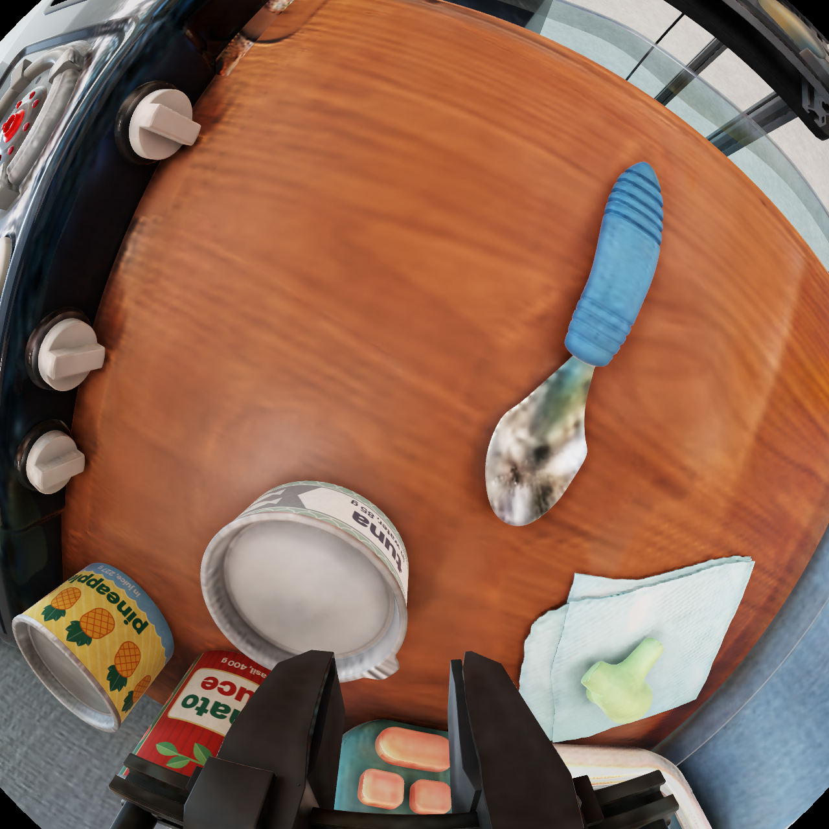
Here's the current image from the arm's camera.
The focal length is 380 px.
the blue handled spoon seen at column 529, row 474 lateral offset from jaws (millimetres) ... 42 right
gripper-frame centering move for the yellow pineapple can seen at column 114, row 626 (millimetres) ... 122 left; 30 down
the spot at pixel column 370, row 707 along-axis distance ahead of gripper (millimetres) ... 57
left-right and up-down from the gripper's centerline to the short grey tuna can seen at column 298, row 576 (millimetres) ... 32 left; 9 up
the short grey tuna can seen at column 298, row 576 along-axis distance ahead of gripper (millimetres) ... 34
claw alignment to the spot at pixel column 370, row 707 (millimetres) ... 16 left; 82 down
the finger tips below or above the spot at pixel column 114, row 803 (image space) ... above
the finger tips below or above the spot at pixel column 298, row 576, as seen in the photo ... below
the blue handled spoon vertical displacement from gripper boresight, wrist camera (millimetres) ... 39 up
